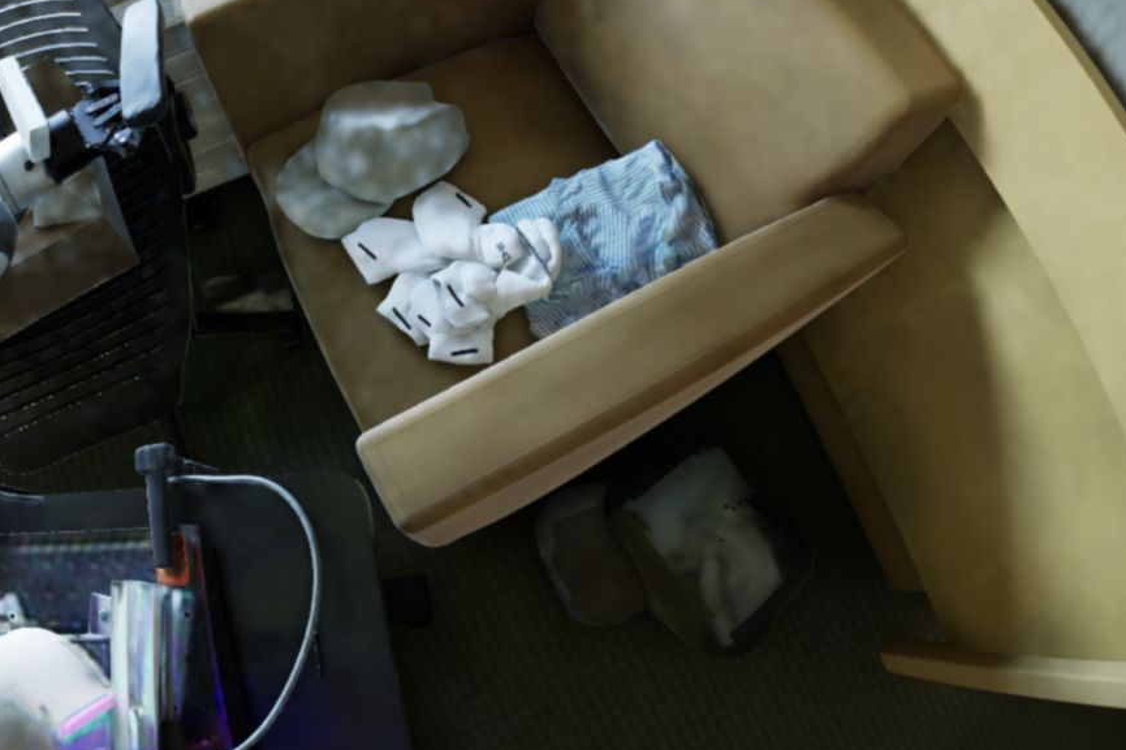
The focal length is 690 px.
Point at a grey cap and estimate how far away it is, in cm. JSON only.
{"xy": [371, 129], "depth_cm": 83.2}
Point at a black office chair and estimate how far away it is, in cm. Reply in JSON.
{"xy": [162, 288], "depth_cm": 83.0}
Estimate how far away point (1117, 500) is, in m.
0.65
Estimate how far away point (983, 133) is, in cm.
65.0
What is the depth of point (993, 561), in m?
0.90
